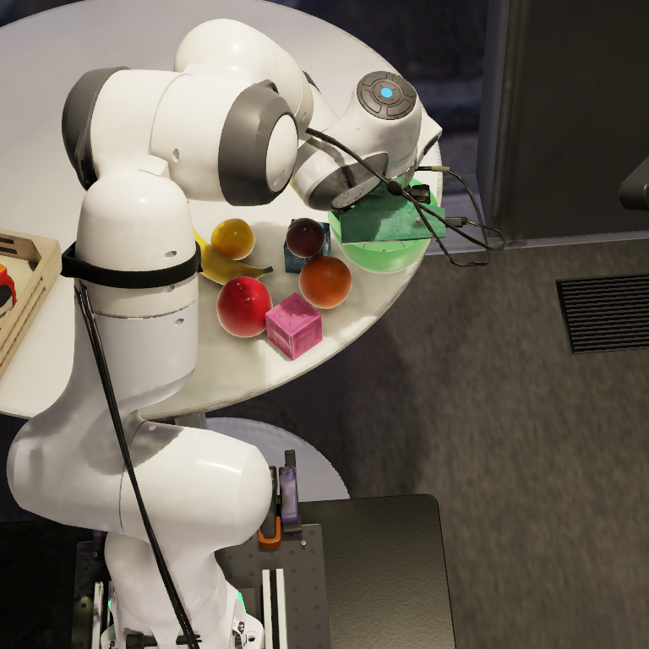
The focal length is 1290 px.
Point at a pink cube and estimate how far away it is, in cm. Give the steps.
Position in the image: (292, 317)
Endpoints: (278, 304), (310, 348)
Size in pixels = sqrt((310 - 278)**2 + (348 - 304)**2) = 54 px
Real size ~ 7.3 cm
Depth = focal length * real size / size in pixels = 1290 * 7.3 / 54 = 174.4 cm
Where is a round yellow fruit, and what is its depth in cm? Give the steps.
Position in the image: (241, 244)
Endpoints: (216, 226), (252, 250)
Size in pixels = sqrt((252 - 216)**2 + (250 - 226)**2) = 43 px
Real size ~ 6.0 cm
Depth = focal length * real size / size in pixels = 1290 * 6.0 / 43 = 180.0 cm
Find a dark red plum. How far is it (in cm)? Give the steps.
Position in the image: (309, 244)
Endpoints: (305, 217), (305, 257)
Size in pixels = 257 - 217 = 40 px
Real size ~ 5.4 cm
Depth = focal length * real size / size in pixels = 1290 * 5.4 / 40 = 174.2 cm
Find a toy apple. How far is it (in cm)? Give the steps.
Position in the image: (235, 313)
Endpoints: (234, 335), (253, 278)
Size in pixels = sqrt((253 - 234)**2 + (335 - 278)**2) = 60 px
Real size ~ 8.0 cm
Depth = focal length * real size / size in pixels = 1290 * 8.0 / 60 = 172.0 cm
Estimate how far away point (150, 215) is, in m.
1.08
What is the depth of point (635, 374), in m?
2.98
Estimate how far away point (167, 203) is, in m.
1.09
